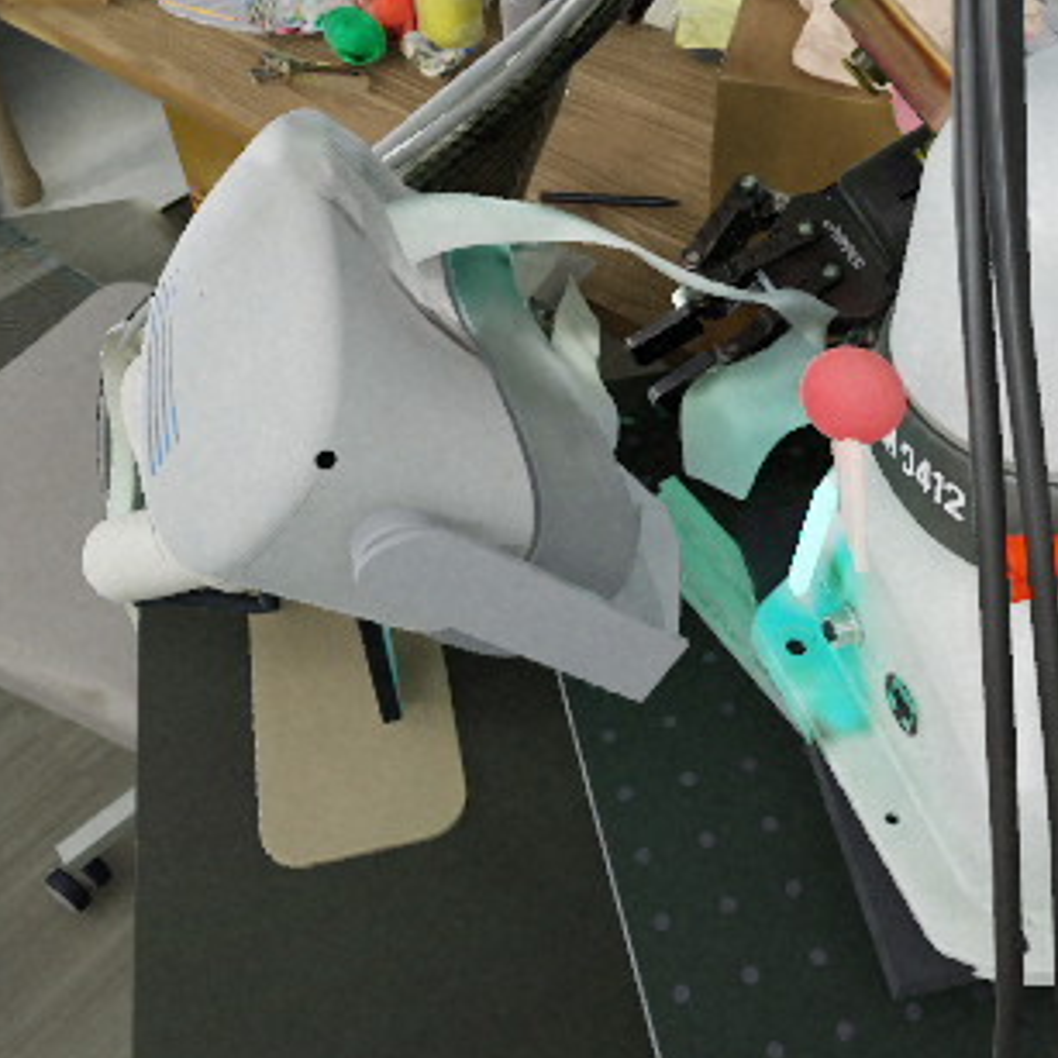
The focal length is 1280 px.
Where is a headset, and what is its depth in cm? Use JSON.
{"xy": [308, 322], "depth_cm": 35.8}
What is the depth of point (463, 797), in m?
0.509
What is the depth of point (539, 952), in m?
0.470
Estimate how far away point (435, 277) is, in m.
0.422
